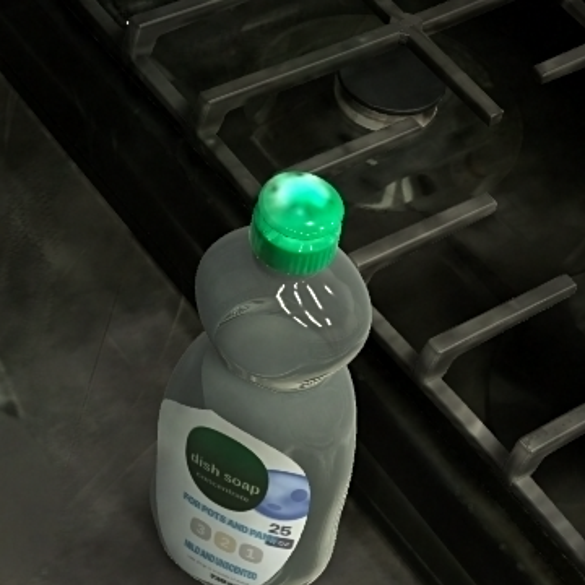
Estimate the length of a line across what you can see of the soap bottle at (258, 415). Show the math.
Physical size ≈ 7.8 cm
Edges: (164, 393), (355, 438)
Size in pixels = √((355 − 164)² + (438 − 393)²) = 196 px
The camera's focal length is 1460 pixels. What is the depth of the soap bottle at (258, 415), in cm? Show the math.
Distance = focal length × physical size ÷ size in pixels = 1460 × 7.8 ÷ 196 = 58.1 cm
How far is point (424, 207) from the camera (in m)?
0.743
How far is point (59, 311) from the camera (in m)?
0.738
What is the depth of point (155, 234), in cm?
75.2
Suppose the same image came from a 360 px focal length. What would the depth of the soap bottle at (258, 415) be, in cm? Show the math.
Distance = focal length × physical size ÷ size in pixels = 360 × 7.8 ÷ 196 = 14.3 cm
